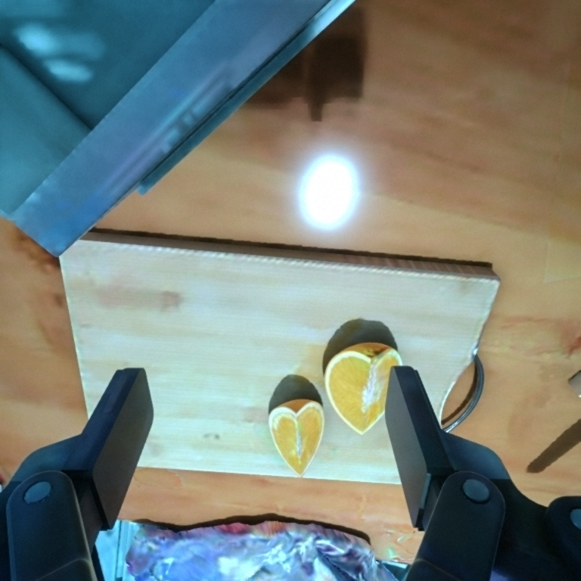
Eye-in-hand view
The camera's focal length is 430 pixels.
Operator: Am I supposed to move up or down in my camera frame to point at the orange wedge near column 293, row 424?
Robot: Down
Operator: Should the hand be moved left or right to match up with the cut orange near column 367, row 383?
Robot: Right
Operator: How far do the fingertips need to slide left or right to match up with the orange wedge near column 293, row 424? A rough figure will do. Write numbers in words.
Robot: One centimetre to the right
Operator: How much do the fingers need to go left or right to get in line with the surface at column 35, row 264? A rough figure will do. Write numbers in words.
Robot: Nineteen centimetres to the left
